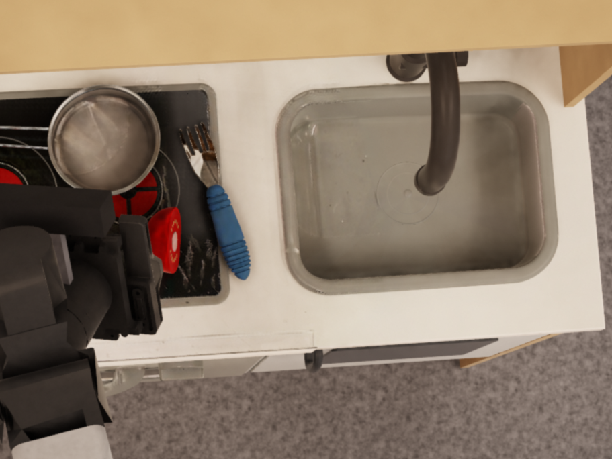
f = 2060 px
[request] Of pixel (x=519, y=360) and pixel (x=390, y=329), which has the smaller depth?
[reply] pixel (x=390, y=329)
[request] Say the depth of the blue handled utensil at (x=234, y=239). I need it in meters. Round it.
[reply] 1.8
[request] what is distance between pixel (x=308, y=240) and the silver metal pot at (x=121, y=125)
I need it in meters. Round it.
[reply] 0.2
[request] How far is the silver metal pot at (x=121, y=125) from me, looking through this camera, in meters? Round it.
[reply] 1.8
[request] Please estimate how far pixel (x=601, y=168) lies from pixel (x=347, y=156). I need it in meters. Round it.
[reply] 0.7
